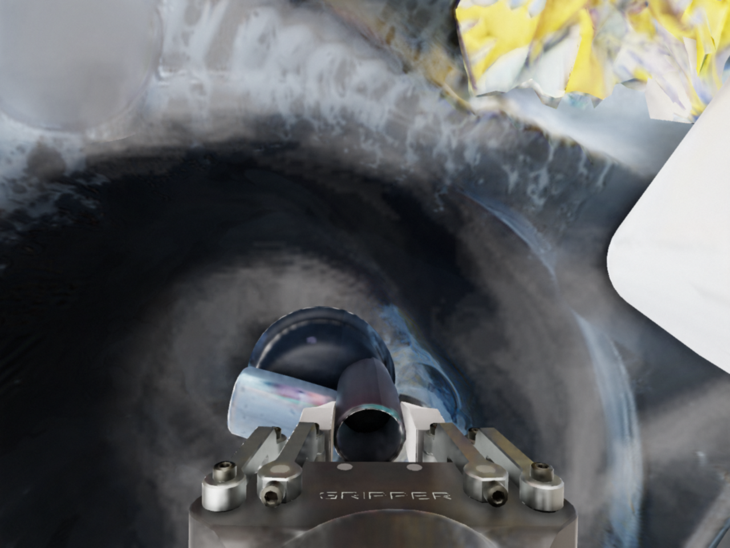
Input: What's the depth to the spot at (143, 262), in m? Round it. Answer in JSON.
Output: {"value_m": 0.36}
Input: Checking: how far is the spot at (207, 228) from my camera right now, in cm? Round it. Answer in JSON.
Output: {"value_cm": 35}
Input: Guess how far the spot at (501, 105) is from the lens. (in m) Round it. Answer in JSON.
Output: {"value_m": 0.26}
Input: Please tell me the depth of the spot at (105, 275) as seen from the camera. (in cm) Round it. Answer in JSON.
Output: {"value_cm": 35}
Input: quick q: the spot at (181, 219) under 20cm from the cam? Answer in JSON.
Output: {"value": false}
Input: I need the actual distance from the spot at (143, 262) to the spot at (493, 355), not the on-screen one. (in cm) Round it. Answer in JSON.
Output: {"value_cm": 28}
